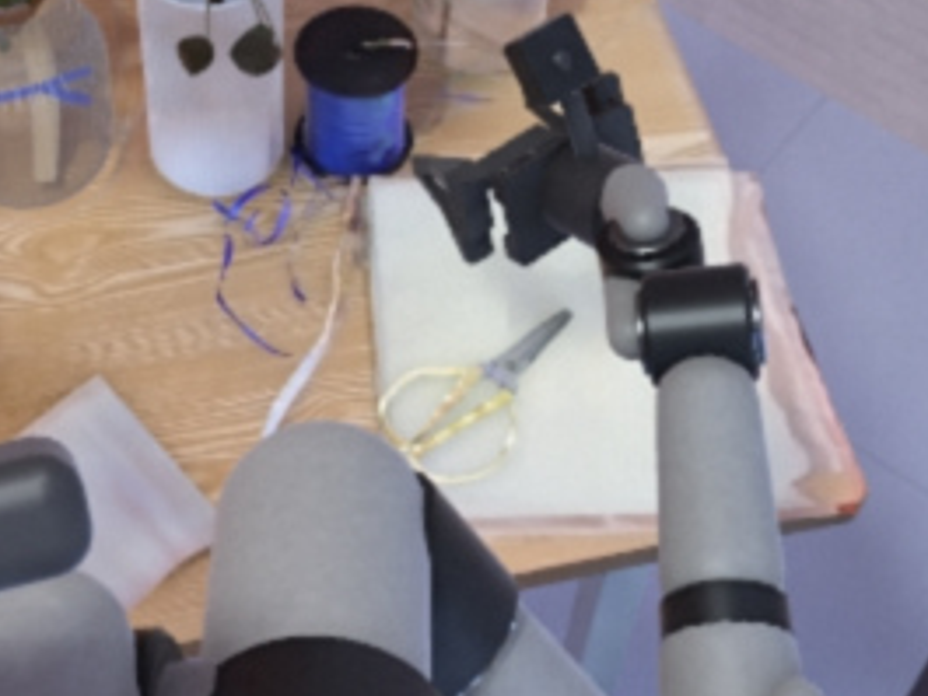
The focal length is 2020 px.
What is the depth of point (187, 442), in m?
1.337
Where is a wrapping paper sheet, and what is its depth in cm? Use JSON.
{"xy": [838, 498], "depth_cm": 133.0}
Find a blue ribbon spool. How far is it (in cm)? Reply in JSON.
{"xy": [341, 82], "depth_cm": 140.3}
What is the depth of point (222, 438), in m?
1.339
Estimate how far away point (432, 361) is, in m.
1.378
